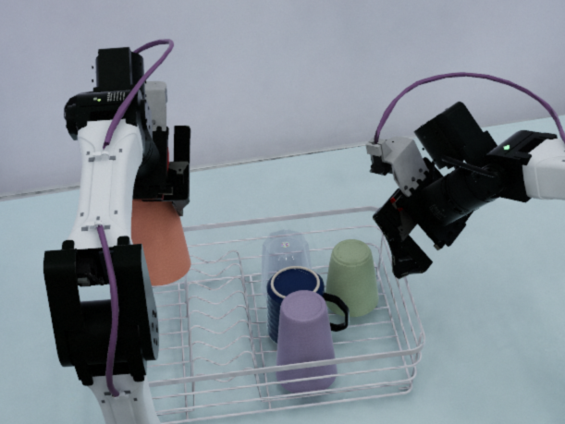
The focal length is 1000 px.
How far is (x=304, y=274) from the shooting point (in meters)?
1.44

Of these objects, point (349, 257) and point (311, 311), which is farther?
point (349, 257)

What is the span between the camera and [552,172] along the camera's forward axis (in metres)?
1.12

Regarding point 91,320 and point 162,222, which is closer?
point 91,320

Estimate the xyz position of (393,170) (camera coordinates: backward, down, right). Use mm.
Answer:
(-1292, -54, 143)

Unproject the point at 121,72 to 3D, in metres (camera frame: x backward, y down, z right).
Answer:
(-1.146, -0.159, -0.183)

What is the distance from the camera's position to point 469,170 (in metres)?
1.22

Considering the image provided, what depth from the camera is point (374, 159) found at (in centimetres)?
130.0

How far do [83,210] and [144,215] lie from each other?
0.33 metres

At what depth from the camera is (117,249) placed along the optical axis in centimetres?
92.8

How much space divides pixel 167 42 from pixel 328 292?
484mm

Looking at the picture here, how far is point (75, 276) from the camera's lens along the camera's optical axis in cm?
92.1

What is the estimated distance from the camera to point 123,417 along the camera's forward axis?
1.04 m

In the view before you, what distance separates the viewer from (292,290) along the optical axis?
4.627 ft

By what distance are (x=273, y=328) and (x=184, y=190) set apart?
0.29 metres

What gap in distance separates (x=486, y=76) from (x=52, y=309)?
2.169ft

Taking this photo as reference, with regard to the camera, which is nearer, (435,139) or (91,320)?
(91,320)
